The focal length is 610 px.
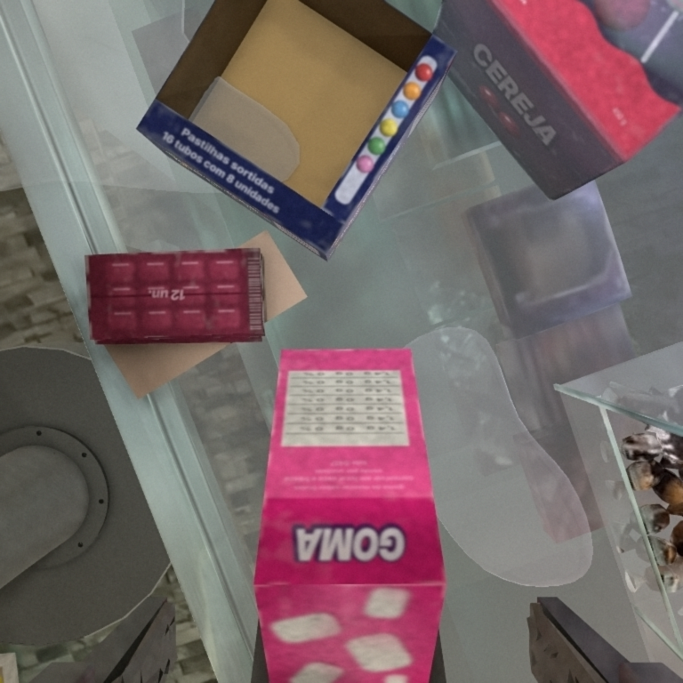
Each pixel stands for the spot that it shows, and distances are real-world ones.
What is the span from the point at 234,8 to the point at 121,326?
0.614 ft

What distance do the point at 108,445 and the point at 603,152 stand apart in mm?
994

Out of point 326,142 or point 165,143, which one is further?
point 326,142

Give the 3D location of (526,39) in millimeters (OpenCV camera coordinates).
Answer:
(81, -132, 267)

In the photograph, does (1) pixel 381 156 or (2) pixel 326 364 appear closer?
(2) pixel 326 364

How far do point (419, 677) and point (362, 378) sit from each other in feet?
0.347

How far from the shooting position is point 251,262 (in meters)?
0.352

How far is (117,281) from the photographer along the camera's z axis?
1.154 feet

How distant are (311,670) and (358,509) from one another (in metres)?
0.060

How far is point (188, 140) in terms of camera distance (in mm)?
312

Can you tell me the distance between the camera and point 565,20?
26.6 centimetres

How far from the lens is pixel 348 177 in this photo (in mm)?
315

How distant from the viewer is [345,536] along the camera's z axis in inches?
7.19

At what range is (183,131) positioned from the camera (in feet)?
1.022

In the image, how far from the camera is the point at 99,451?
107.5 centimetres

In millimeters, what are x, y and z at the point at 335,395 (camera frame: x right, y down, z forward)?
(-2, 20, 232)

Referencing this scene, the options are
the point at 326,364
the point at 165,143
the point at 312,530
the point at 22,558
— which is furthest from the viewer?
the point at 22,558
